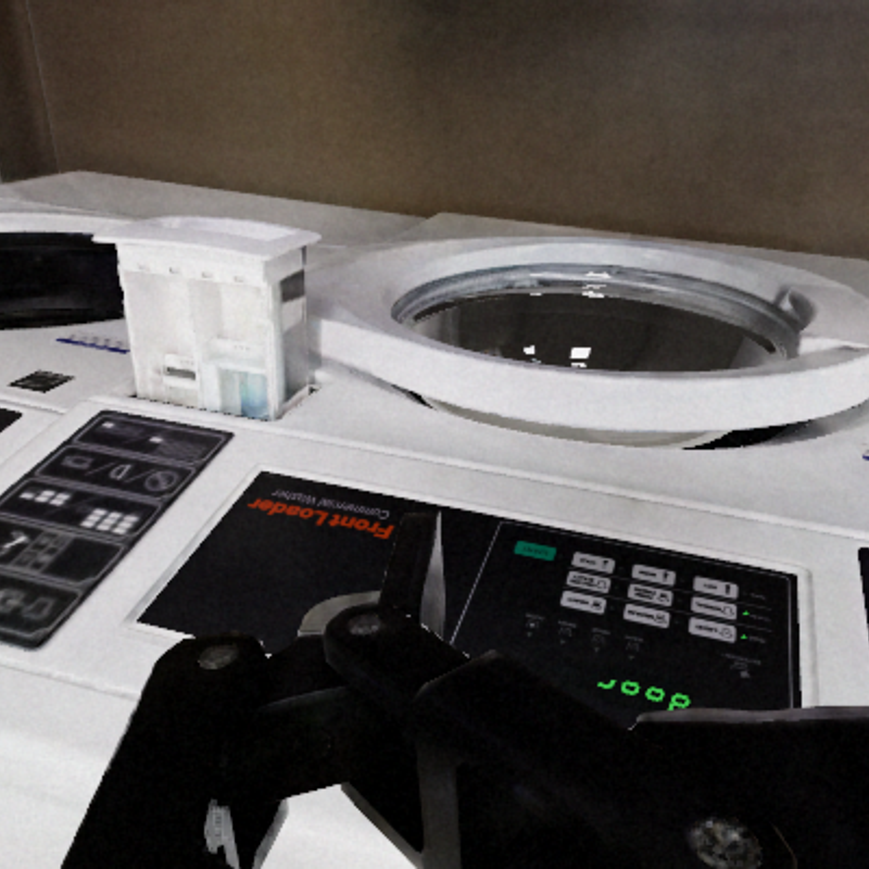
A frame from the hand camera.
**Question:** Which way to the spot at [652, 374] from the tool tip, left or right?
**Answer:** Right.

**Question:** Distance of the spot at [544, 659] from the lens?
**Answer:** About 40.3 centimetres.

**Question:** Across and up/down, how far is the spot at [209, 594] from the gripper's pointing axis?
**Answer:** Left 18.4 centimetres and down 15.1 centimetres.

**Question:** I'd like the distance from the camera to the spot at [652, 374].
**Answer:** About 57.9 centimetres.

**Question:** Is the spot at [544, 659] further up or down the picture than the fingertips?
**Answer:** Down.

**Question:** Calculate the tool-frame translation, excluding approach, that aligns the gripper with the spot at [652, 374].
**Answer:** Right 8.9 centimetres and down 7.5 centimetres.

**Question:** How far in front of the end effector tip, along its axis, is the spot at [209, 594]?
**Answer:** About 23.2 centimetres.

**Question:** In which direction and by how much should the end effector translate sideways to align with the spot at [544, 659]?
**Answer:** Left 0.4 centimetres.

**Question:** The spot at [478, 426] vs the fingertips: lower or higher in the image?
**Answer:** Higher.

